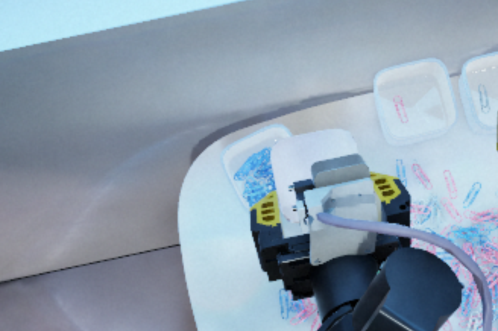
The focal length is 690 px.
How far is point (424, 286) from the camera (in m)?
0.451
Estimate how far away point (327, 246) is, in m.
0.530
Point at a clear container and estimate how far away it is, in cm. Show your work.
Pixel: (419, 99)
Edges: (405, 63), (425, 140)
Span in pixels = √((425 − 405)² + (140 − 63)²) = 80 px
Real span ≈ 7.8 cm
Distance = focal length × real span / span in pixels = 690 × 7.8 / 80 = 67.3 cm
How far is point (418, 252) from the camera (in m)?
0.469
